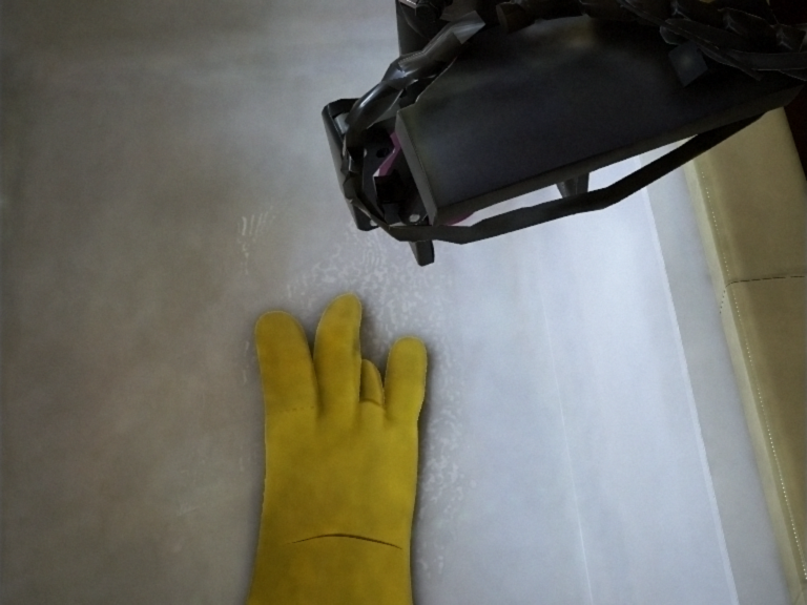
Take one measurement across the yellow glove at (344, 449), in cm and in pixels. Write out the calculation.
Physical size ≈ 9.3 cm
Endpoints: (264, 447), (418, 452)
Apparent size = √((418 - 264)² + (452 - 447)²) = 154 px
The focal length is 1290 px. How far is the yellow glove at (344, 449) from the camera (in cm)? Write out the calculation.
Depth = focal length × physical size / apparent size = 1290 × 9.3 / 154 = 77.9 cm
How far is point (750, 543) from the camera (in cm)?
59.6
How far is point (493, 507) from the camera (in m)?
0.772
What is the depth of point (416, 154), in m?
0.419
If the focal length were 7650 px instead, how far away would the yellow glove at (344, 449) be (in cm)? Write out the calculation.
Depth = focal length × physical size / apparent size = 7650 × 9.3 / 154 = 462.0 cm
